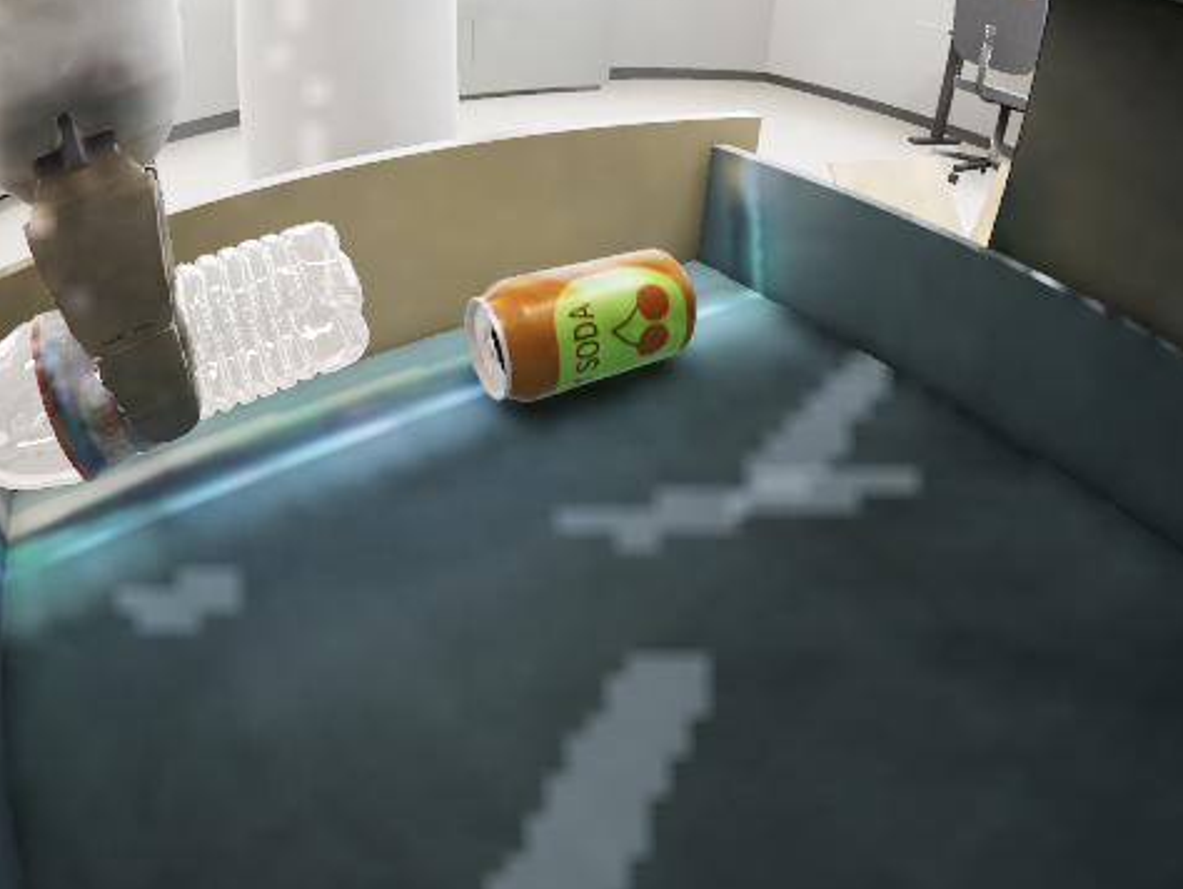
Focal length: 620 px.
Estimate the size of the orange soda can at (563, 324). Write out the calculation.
Actual span ~ 12.8 cm
Opposite edges: (471, 355), (690, 284)
Apparent span = sqrt((690 - 471)**2 + (355 - 284)**2) = 230 px
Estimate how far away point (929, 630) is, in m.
0.229
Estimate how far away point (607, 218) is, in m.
0.428
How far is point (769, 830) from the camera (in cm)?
15.8
